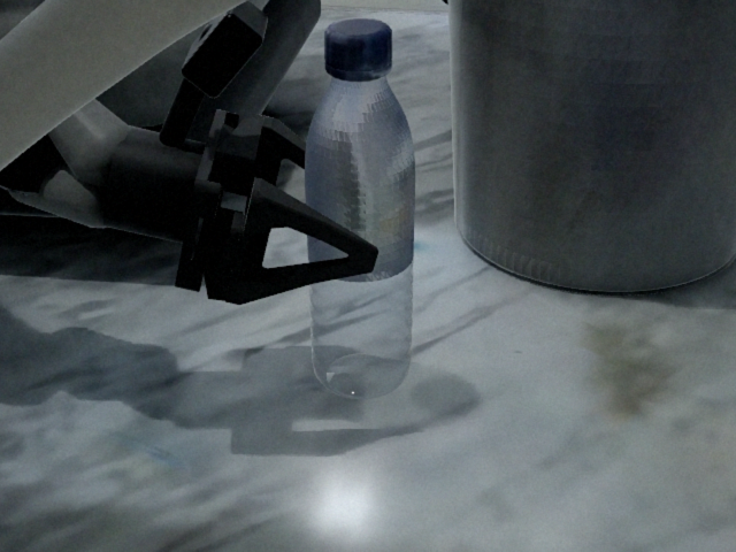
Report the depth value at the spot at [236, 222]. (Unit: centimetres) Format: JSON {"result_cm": 53.6}
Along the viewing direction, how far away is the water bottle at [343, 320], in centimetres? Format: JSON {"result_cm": 58.8}
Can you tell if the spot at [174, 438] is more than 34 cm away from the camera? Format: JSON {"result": true}
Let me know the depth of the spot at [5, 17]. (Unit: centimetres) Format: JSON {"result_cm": 69.7}
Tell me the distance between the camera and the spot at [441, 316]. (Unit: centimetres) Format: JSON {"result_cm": 72.5}
